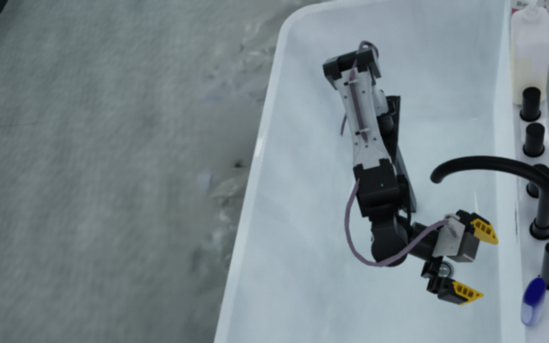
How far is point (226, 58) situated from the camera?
2.574 meters

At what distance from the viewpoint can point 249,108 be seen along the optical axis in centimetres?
235.0

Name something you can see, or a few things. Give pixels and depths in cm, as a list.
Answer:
- black gooseneck tub spout (508, 164): 86.8 cm
- blue bottle (531, 318): 91.8 cm
- black tap knob (527, 113): 117.7 cm

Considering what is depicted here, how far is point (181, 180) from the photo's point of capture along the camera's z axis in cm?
229.0

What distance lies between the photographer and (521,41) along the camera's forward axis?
1050mm

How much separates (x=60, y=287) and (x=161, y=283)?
0.534m

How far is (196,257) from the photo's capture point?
6.752 feet

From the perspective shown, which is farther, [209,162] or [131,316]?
[209,162]

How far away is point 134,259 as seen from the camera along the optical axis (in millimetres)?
2174

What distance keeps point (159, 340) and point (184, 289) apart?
208 millimetres

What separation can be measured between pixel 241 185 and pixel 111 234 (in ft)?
2.164

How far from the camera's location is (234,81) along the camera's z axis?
2472mm

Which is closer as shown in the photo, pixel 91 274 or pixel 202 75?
pixel 91 274

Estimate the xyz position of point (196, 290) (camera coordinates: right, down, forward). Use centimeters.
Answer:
(-30.5, 46.8, 198.2)

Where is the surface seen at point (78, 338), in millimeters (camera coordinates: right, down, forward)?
(-810, 689, 2082)

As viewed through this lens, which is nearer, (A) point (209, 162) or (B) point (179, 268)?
(B) point (179, 268)

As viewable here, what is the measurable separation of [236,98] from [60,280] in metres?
1.155

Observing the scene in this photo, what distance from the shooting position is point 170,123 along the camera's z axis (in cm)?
249.8
